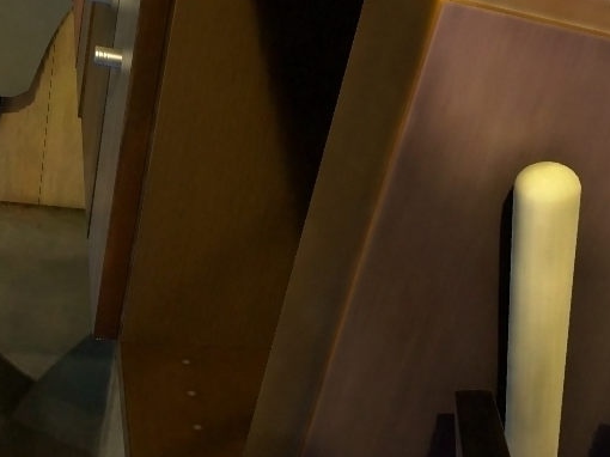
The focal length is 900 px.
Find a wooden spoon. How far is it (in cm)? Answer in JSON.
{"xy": [536, 276], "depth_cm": 15.6}
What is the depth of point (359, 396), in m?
0.175
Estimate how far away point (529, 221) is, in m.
0.150
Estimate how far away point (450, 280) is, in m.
0.166
